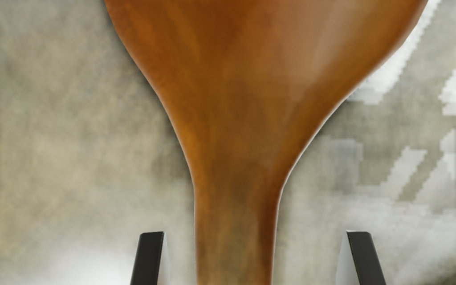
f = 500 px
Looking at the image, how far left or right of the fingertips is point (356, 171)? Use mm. Right: 29 millimetres
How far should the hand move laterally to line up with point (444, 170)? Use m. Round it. Right: 0.05 metres
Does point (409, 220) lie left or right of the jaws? Right
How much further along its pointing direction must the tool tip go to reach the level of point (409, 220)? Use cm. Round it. About 1 centimetre
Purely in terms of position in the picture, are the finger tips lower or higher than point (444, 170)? Lower
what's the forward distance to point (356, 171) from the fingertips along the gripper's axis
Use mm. About 12 millimetres
